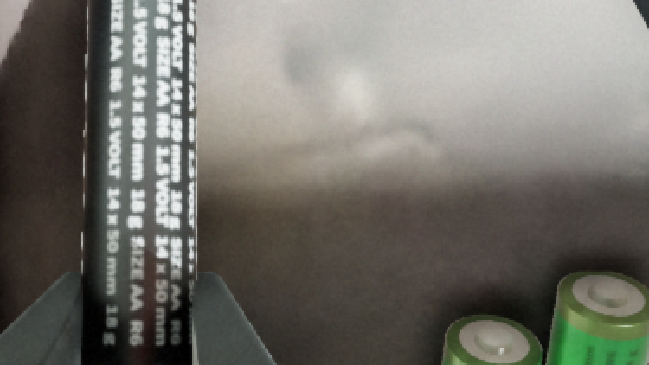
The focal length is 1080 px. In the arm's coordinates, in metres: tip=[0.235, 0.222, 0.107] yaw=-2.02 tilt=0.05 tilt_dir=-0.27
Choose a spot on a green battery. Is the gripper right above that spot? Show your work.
Green battery: at (613, 346)
Spot straight below the gripper: (152, 215)
Gap right in the image ≈ 0.066 m
Gap up in the image ≈ -0.013 m
Image right, in the arm's axes = (cos(yaw), sin(yaw)) = (cos(-2.02), sin(-2.02)) = (-0.434, -0.901)
Image up, in the arm's axes = (-sin(yaw), cos(yaw)) = (0.901, -0.434)
Move = gap right × image right + gap up × image up = 0.066 × (-0.434, -0.901) + (-0.013) × (0.901, -0.434) = (-0.040, -0.054) m
New position = tip + move = (0.235, 0.222) + (-0.040, -0.054) = (0.195, 0.168) m
Distance to move = √((-0.040)² + (-0.054)²) = 0.067 m
Lined up (within 0.02 m)? 0.067 ≥ 0.02, so no
